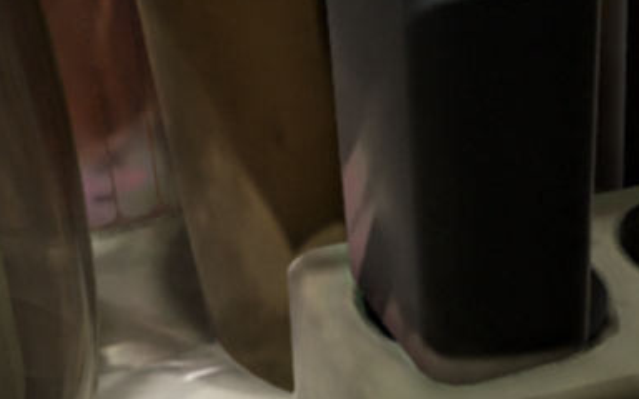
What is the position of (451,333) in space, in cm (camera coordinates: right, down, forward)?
(1.8, 1.8, 13.9)

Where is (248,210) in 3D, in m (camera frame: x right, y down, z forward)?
(-0.013, 0.002, 0.189)

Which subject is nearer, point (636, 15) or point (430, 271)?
point (430, 271)

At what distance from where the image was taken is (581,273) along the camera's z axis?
14.2 centimetres

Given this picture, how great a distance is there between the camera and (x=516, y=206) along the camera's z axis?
0.133 metres

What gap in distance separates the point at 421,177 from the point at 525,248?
0.058 ft

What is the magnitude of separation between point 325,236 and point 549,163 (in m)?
0.060

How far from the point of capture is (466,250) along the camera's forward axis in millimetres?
134

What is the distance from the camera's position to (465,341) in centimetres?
14.0

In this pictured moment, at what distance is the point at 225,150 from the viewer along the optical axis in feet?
0.608

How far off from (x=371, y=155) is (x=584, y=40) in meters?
0.034

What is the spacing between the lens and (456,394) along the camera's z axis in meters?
0.142

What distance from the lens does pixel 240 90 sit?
6.92 inches

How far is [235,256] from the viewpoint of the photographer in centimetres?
19.9

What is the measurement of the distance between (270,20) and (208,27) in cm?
1.3

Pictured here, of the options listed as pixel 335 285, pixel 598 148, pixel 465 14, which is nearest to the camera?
pixel 465 14

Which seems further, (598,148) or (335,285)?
(598,148)
